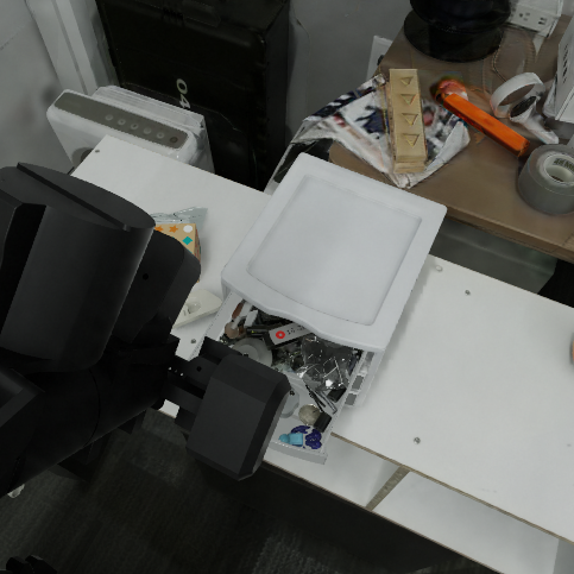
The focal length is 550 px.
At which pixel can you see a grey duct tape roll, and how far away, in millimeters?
(541,166), 910 millimeters

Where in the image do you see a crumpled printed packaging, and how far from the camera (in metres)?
(370,144), 0.986 metres

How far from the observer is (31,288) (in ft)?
0.606

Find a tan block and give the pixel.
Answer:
(409, 90)

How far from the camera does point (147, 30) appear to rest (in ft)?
4.783

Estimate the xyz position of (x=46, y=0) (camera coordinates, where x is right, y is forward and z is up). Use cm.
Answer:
(-61.5, 140.7, 73.3)

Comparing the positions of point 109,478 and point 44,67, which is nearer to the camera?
point 109,478

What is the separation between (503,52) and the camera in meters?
1.134

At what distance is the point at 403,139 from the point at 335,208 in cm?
40.9

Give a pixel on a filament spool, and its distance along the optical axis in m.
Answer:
(453,8), 1.062 m

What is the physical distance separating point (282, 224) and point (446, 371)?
287 millimetres

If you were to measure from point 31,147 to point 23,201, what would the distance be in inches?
66.39

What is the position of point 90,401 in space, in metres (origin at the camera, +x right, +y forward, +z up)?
(-0.086, 0.240, -0.050)

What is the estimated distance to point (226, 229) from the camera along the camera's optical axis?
79.1 centimetres

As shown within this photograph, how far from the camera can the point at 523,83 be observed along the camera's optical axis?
0.952 meters

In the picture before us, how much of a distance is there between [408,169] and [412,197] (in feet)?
1.191

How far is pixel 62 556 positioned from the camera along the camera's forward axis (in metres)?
1.320

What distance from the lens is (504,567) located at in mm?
843

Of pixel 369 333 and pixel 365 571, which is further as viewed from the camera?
pixel 365 571

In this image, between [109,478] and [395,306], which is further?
[109,478]

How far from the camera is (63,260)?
18.4 centimetres
